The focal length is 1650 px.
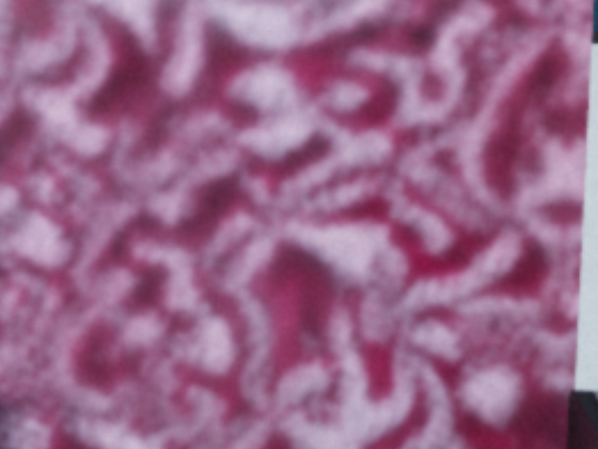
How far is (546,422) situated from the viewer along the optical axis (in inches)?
6.03

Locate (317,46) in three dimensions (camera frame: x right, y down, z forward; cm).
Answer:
(0.2, -1.5, 14.4)

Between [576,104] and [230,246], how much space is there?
33 millimetres

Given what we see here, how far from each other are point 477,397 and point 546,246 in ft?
0.050

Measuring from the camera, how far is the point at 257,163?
14.7 cm

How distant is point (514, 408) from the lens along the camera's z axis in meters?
0.153

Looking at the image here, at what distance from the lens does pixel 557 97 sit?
5.73 inches

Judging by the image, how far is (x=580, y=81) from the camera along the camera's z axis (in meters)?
0.145

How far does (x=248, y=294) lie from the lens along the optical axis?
0.150 metres

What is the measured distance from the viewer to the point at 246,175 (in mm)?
147

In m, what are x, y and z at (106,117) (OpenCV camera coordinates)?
(-0.017, -0.009, 0.145)

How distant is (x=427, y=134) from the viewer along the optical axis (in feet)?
0.479

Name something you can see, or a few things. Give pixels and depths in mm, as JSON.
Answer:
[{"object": "card", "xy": [312, 292], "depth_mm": 150}]

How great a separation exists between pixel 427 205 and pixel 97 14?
3.4 cm
